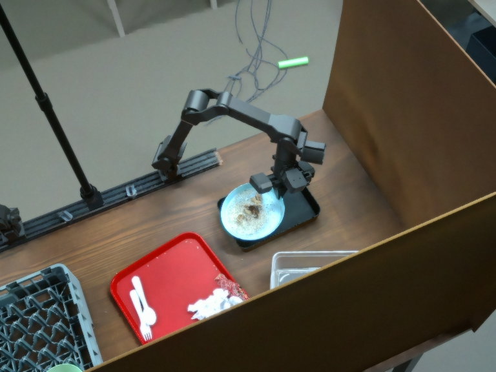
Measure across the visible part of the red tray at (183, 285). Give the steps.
Physical size ≈ 30.4 cm
Opposite edges: (125, 317), (218, 259)
Size in pixels = √((218 − 125)² + (317 − 259)²) = 110 px
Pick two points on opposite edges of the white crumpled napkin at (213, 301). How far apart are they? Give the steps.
Physical size ≈ 10.6 cm
Opposite edges: (194, 314), (227, 294)
Size in pixels = √((227 − 194)² + (314 − 294)²) = 39 px
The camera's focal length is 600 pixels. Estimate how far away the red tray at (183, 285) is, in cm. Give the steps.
Distance = focal length × physical size ÷ size in pixels = 600 × 30.4 ÷ 110 = 165.8 cm
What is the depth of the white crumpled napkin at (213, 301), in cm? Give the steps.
Distance = focal length × physical size ÷ size in pixels = 600 × 10.6 ÷ 39 = 163.1 cm
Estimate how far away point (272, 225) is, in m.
1.715
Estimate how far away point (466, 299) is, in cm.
139.6
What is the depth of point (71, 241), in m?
1.811
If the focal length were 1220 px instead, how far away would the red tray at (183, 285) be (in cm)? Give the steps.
Distance = focal length × physical size ÷ size in pixels = 1220 × 30.4 ÷ 110 = 337.2 cm
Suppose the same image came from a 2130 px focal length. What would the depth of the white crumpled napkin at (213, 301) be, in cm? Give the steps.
Distance = focal length × physical size ÷ size in pixels = 2130 × 10.6 ÷ 39 = 578.9 cm
